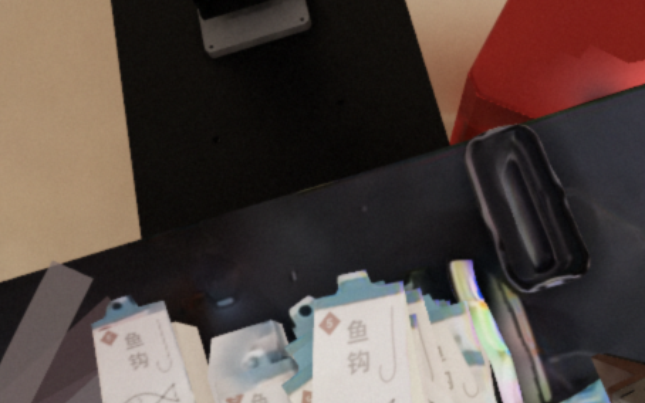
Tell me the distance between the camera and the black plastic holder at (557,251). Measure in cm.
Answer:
It's roughly 33.5 centimeters from the lens.
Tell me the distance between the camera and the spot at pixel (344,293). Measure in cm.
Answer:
It's roughly 32.7 centimeters from the lens.
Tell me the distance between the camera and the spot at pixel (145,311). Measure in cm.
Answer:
It's roughly 34.7 centimeters from the lens.
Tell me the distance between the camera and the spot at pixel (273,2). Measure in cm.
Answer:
It's roughly 89.7 centimeters from the lens.
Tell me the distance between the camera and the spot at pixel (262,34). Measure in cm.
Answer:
It's roughly 88.1 centimeters from the lens.
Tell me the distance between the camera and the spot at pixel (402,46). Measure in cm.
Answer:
It's roughly 83.4 centimeters from the lens.
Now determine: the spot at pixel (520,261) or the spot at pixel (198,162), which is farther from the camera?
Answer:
The spot at pixel (198,162) lies farther out.
